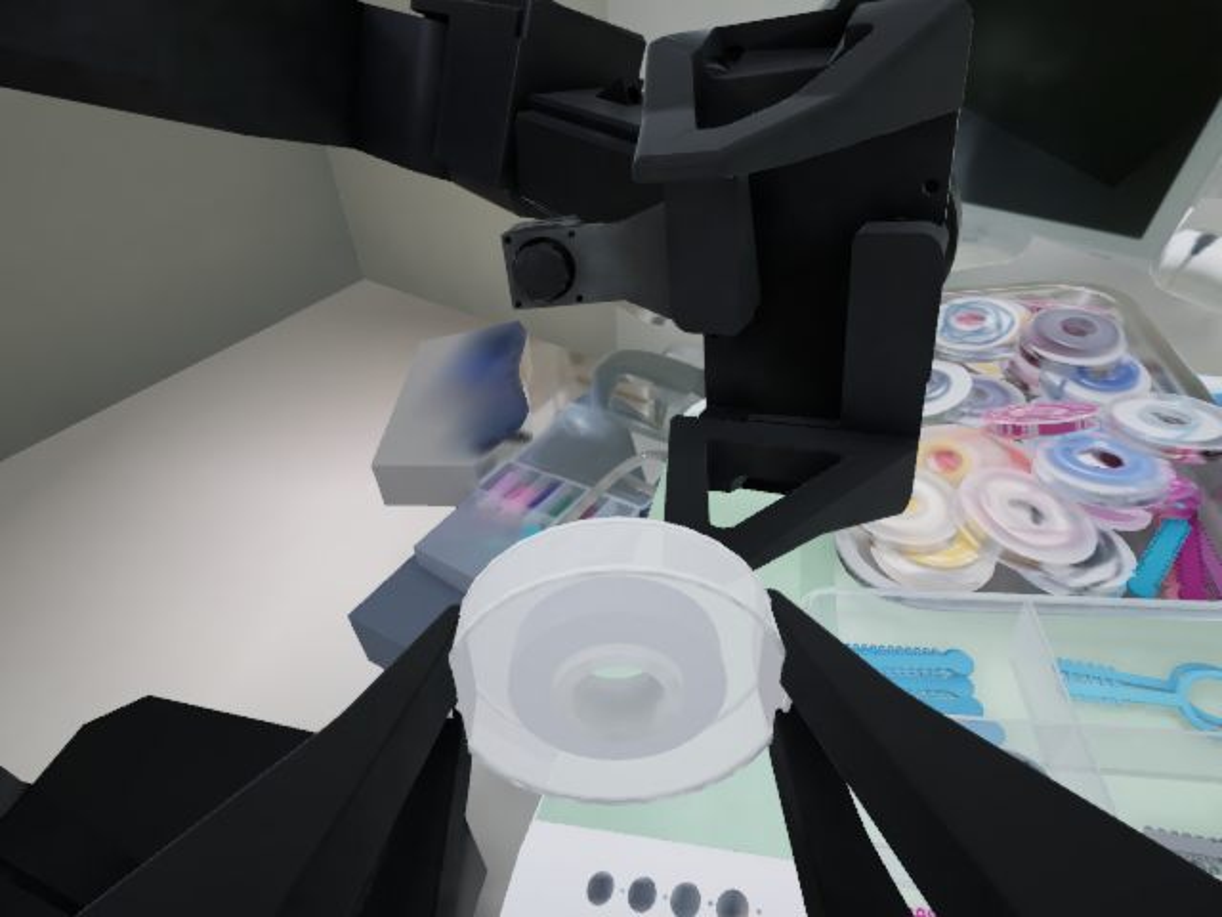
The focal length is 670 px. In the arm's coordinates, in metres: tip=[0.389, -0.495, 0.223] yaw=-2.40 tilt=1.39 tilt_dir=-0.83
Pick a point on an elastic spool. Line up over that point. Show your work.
Elastic spool: at (1138, 413)
Going straight down, the gripper lands: below the picture
Offset right in the picture: about 0.269 m
Offset up in the picture: about 0.190 m
Picture right, in the arm's axes = (cos(yaw), sin(yaw)) = (cos(-2.40), sin(-2.40)) = (-0.737, -0.675)
Picture up, in the arm's axes = (-sin(yaw), cos(yaw)) = (0.675, -0.737)
Move = offset right * picture right + offset up * picture up = 0.269 * (-0.737, -0.675) + 0.190 * (0.675, -0.737) = (-0.070, -0.322) m
Goal = tip + move = (0.389, -0.495) + (-0.070, -0.322) = (0.319, -0.817) m
Distance to move = sqrt((-0.070)^2 + (-0.322)^2) = 0.330 m
Lined up to begin with (within 0.02 m)? 0.330 >= 0.02, so no
